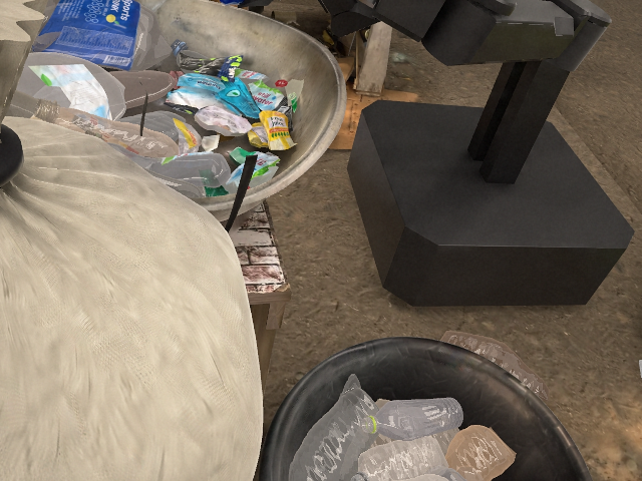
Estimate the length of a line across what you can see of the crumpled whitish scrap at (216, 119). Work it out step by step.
Actual span ≈ 8.6 cm
Edges: (197, 112), (247, 132)
Span in the image = √((247 - 197)² + (132 - 112)²) = 54 px
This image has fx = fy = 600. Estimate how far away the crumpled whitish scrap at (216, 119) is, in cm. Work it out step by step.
Depth = focal length × actual span / span in the image = 600 × 8.6 / 54 = 95.6 cm
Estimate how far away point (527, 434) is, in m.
1.130
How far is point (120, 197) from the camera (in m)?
0.470
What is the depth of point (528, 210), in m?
1.460
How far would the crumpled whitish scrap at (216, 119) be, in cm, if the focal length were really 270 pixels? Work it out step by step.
Depth = focal length × actual span / span in the image = 270 × 8.6 / 54 = 43.0 cm
